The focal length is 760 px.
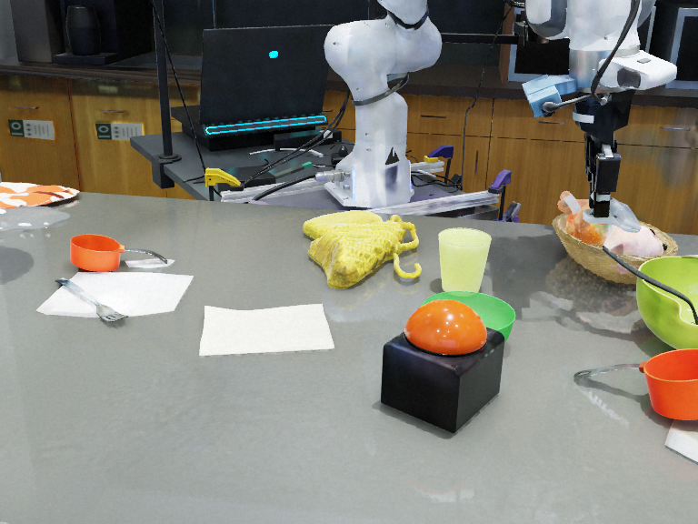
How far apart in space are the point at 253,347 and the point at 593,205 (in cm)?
50.4

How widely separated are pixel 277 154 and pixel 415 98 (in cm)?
95.0

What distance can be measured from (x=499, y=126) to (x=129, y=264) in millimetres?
2041

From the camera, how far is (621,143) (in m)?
2.899

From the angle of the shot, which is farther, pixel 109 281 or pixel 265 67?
pixel 265 67

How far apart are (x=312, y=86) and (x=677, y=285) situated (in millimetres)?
1439

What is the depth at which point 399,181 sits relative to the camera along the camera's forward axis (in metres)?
1.667

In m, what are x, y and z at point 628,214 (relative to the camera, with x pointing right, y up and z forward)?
(0.388, 0.066, 1.057)

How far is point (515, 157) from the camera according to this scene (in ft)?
9.784

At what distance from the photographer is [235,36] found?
2.046 meters

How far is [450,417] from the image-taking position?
0.798 meters

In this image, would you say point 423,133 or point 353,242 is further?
point 423,133

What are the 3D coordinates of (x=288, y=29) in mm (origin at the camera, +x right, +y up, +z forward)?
(-168, 644, 2110)

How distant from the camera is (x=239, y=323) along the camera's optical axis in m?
1.026

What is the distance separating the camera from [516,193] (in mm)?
3034

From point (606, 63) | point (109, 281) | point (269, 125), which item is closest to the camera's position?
point (606, 63)

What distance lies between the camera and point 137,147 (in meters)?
2.265
